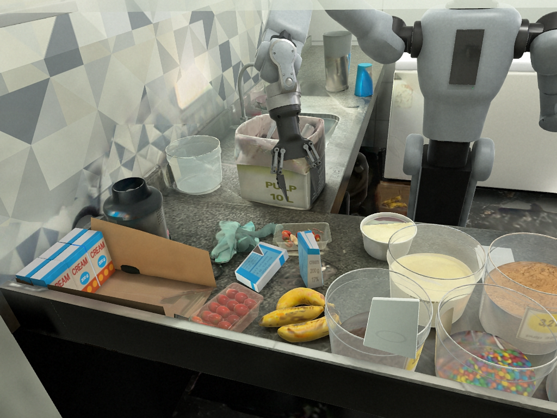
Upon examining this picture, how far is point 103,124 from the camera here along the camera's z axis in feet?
3.652

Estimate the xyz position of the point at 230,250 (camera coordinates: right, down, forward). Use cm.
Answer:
(-12.2, 10.7, 106.0)

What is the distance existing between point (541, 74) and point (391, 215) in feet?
2.106

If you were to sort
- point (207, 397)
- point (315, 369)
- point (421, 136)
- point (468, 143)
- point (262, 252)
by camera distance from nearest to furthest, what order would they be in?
point (315, 369) → point (262, 252) → point (468, 143) → point (421, 136) → point (207, 397)

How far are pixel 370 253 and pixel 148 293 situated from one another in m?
0.550

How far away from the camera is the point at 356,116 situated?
189.2 cm

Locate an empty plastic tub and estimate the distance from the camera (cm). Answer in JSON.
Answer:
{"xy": [200, 152], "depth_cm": 146.9}

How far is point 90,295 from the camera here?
2.697ft

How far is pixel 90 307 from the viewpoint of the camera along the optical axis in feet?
2.615

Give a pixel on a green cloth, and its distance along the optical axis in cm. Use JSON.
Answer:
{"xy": [224, 247], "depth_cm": 106.6}

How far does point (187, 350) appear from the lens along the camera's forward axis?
30.30 inches

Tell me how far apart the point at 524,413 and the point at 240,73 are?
1.476 meters

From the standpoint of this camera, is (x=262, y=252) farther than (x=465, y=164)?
No

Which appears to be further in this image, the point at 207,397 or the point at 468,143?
the point at 207,397

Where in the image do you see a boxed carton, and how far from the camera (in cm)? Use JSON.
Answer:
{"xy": [100, 251], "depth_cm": 99.5}

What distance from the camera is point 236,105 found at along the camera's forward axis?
6.362 ft

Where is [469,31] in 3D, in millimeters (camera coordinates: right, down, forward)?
(515, -478, 1116)

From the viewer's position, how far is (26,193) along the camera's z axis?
904 millimetres

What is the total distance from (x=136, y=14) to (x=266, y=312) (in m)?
0.928

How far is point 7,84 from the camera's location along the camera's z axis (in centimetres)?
83.7
